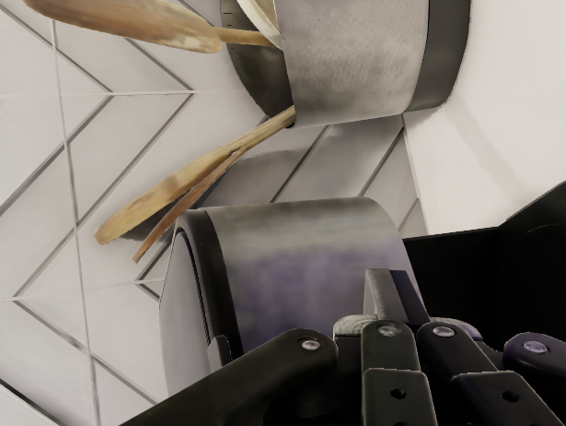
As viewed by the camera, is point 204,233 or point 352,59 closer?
point 204,233

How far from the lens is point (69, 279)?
39.2 cm

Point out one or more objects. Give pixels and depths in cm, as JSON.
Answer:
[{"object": "wooden spoon", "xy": [192, 195], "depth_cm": 37.4}]

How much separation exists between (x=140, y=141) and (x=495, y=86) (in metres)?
0.268

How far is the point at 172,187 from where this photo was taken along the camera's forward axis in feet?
1.279

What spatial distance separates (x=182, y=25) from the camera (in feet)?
1.139

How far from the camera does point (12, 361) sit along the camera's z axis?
1.214 feet

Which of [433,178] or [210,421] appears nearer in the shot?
[210,421]

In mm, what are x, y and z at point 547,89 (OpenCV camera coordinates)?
(169, -79, 357)

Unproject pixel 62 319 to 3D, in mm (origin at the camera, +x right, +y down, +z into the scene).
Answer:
(-154, 74, 384)

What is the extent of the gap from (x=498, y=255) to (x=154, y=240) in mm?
222

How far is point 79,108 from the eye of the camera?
424 mm

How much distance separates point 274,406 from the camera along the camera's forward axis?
0.125 m

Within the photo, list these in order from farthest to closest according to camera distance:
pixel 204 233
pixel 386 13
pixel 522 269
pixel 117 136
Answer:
pixel 117 136 → pixel 386 13 → pixel 522 269 → pixel 204 233

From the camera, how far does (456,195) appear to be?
453mm

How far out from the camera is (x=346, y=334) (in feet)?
0.437

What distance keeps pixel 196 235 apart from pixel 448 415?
0.363 ft

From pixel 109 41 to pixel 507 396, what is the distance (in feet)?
1.404
